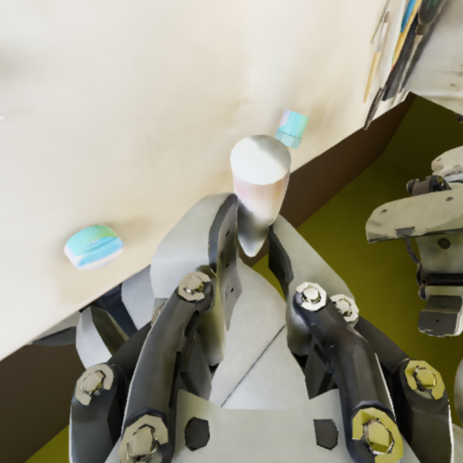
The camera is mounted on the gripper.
Find the left/right offset of the small jar @ <290, 129> relative to the tips of the gripper.
right: 38 mm
How much do the fingers need to go left or right to get in line with the thin wooden paintbrush @ <381, 41>?
right: 154 mm
How far forward along the approach axis does the thin wooden paintbrush @ <381, 41> sit relative to the gripper's fingertips?
281 mm
If the gripper moves 300 mm in the direction it points, is it still short of the small jar @ <290, 129>, or not?
nope
